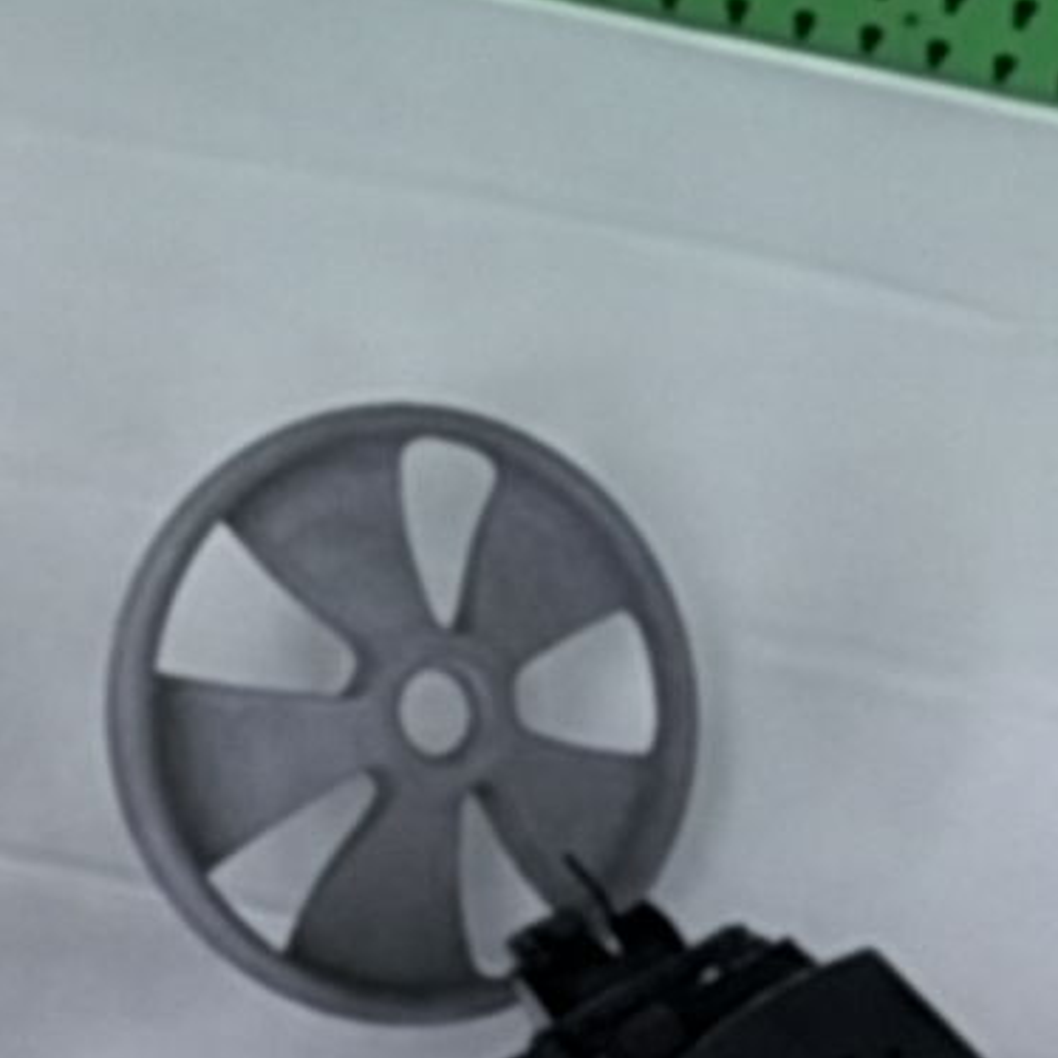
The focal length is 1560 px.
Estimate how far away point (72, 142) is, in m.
1.07
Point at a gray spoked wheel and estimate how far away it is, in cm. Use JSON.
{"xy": [301, 527], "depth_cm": 72.5}
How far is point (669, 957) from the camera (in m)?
0.65
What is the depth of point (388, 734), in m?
0.71
